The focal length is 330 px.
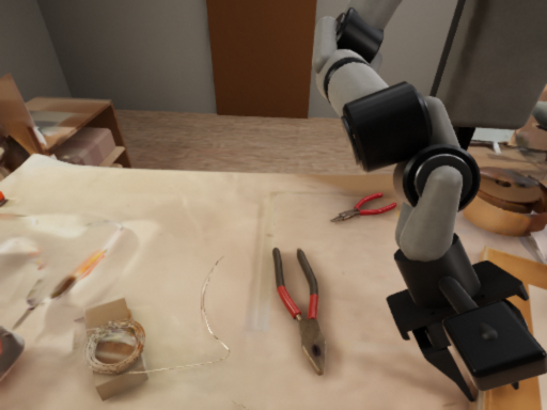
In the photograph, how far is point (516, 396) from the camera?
0.295 meters

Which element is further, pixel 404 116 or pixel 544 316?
pixel 544 316

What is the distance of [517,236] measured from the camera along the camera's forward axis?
48.5cm

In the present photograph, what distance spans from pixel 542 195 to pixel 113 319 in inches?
24.52

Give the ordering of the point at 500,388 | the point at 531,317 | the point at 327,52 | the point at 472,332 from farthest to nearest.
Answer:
the point at 327,52 → the point at 531,317 → the point at 500,388 → the point at 472,332

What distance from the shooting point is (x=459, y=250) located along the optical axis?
0.270 m

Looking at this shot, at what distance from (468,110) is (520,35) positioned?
0.460ft

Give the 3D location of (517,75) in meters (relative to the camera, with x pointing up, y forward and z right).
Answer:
(0.238, 0.601, 0.447)

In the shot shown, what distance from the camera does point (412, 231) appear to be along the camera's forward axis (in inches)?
10.49

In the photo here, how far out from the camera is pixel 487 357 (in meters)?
0.194

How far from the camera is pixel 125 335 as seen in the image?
0.329m

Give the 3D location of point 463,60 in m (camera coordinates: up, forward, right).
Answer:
(0.267, 0.605, 0.350)

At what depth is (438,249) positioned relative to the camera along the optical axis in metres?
0.260

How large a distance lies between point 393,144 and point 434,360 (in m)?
0.180

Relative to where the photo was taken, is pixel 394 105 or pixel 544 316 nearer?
pixel 394 105

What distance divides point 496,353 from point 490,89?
596 mm

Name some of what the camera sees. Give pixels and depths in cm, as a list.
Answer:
- red handled pliers (344, 214): 51.3 cm
- brown block (118, 384): 30.1 cm

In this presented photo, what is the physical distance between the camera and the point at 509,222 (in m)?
0.471
